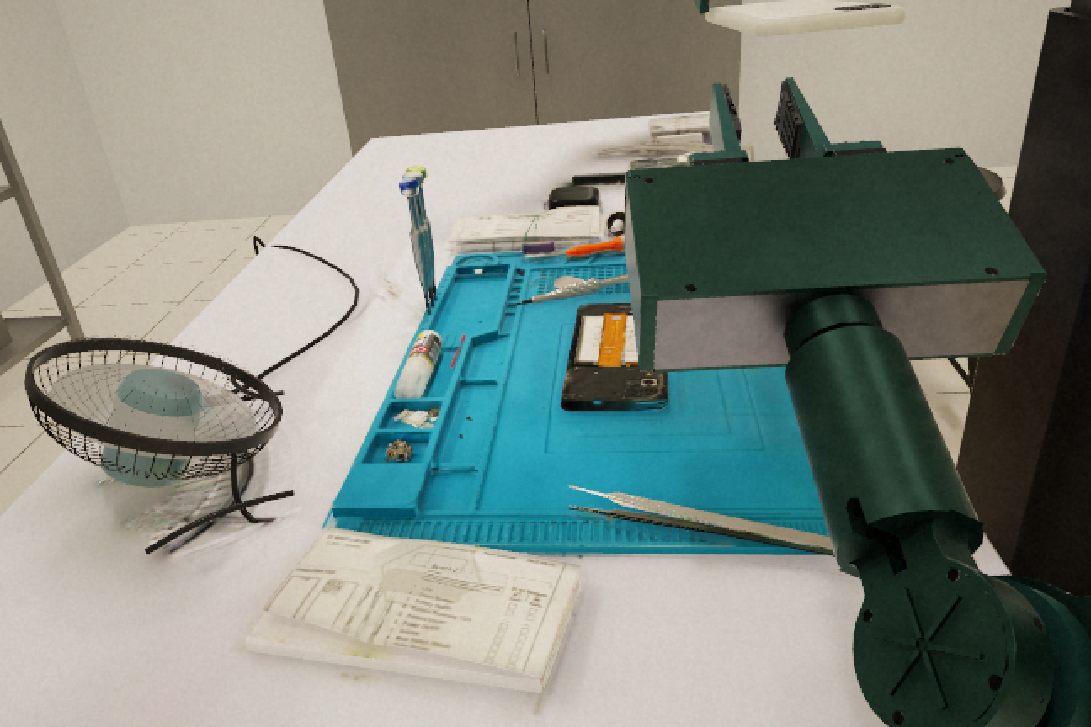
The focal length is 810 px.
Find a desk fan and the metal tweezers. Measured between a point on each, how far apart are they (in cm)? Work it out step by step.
Desk fan: pixel (212, 423), depth ≈ 51.3 cm
Metal tweezers: pixel (797, 539), depth ≈ 42.2 cm
Offset across the image ≈ 34.4 cm
Depth offset = 51.3 - 42.2 = 9.1 cm
Total distance = sqrt(offset across the image^2 + depth offset^2) = sqrt(34.4^2 + 9.1^2) = 35.6 cm
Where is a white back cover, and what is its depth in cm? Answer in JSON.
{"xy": [872, 15], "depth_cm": 41.8}
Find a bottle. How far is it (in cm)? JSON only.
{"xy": [420, 350], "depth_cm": 62.8}
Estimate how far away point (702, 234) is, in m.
0.334
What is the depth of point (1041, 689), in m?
0.209
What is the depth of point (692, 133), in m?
1.176
